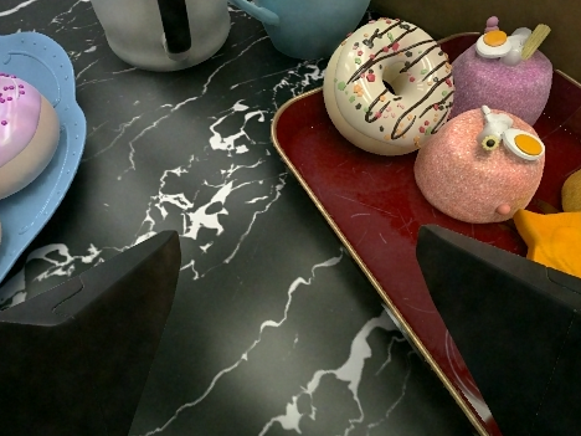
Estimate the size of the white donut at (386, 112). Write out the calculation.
Actual size: about 6.5 cm
Edges: (342, 134), (434, 41)
Apparent size = sqrt((434 - 342)^2 + (134 - 41)^2) = 131 px
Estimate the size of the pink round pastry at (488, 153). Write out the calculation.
Actual size: about 5.5 cm
Edges: (448, 215), (514, 115)
Apparent size = sqrt((514 - 448)^2 + (215 - 115)^2) = 120 px
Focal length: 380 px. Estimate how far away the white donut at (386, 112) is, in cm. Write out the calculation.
Distance = focal length * actual size / apparent size = 380 * 6.5 / 131 = 18.9 cm
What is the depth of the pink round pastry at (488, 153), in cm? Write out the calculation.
Distance = focal length * actual size / apparent size = 380 * 5.5 / 120 = 17.4 cm
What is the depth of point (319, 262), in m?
0.18
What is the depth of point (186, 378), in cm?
15.5
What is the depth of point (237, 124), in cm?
22.8
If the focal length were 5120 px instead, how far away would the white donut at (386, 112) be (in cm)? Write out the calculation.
Distance = focal length * actual size / apparent size = 5120 * 6.5 / 131 = 254.0 cm
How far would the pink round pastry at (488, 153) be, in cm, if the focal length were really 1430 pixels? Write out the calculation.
Distance = focal length * actual size / apparent size = 1430 * 5.5 / 120 = 65.5 cm
